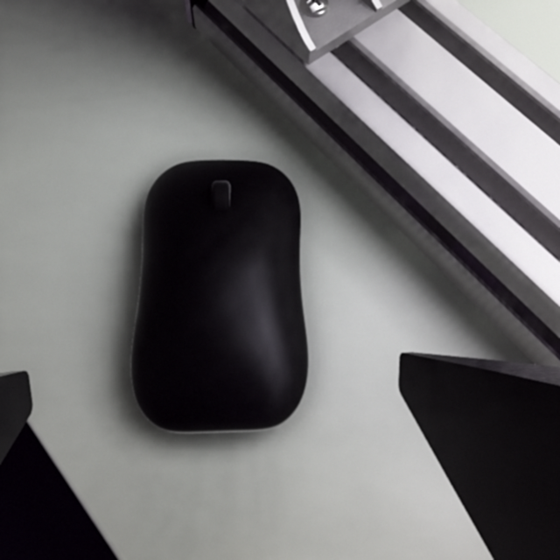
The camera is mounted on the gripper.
The straight-line distance between the gripper tips and the computer mouse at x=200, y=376 is 45 mm.
Relative to the gripper's fingertips, the surface at x=35, y=207 is positioned 83 mm left, 35 mm up and 113 mm forward.
Measured from the fingertips, the surface at x=234, y=283 is 54 mm away.
To line the gripper up with the surface at x=107, y=269, it should move 50 mm left and 10 mm up.
The forward distance from the fingertips along the approach axis to the surface at x=107, y=269 is 96 mm.
